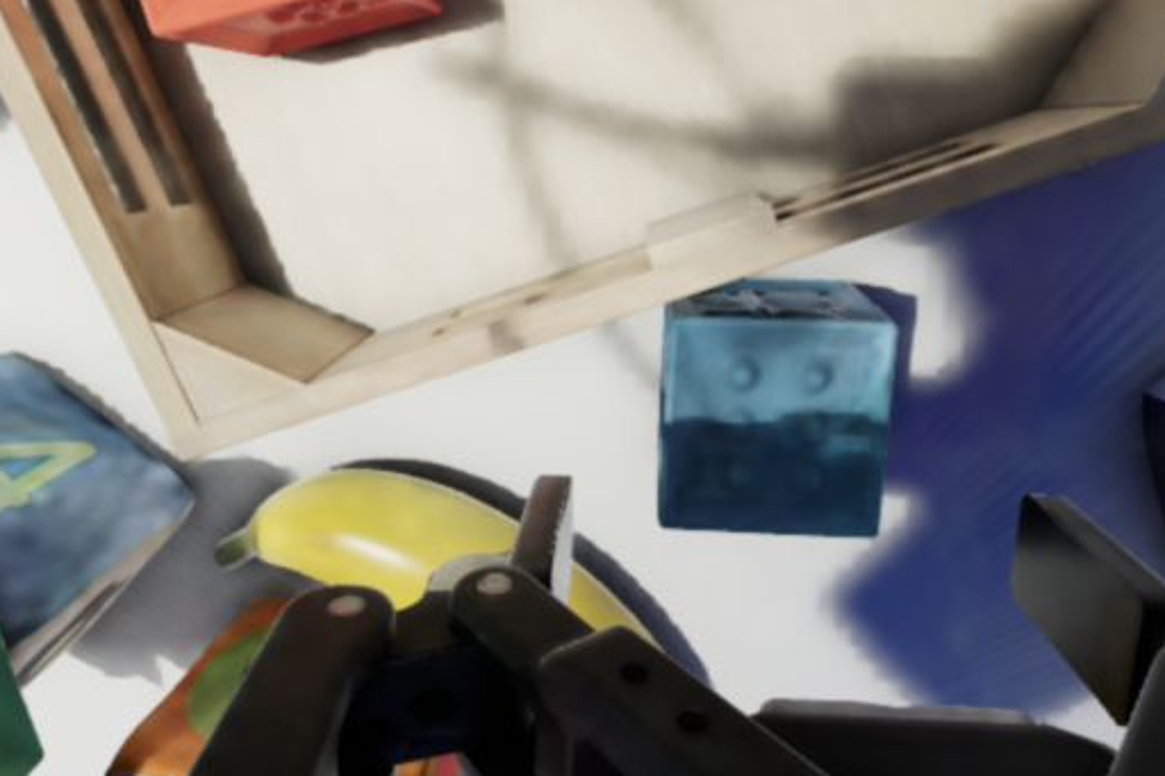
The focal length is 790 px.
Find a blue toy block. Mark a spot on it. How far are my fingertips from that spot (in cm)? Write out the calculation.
Where the fingertips would meet: pixel (781, 503), depth ≈ 16.5 cm
Blue toy block: pixel (799, 451), depth ≈ 19.3 cm
Ahead = object depth - fingertip depth = 19.3 - 16.5 = 2.8 cm
Right of the fingertips ≈ 1.0 cm
Down from the fingertips ≈ -0.6 cm
Straight-line distance = √(ahead² + right² + down²) = √(2.8² + 1.0² + (-0.6)²) = 3.0 cm
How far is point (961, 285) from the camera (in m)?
0.23
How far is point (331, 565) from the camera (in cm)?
22.2
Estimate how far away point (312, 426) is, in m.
0.25
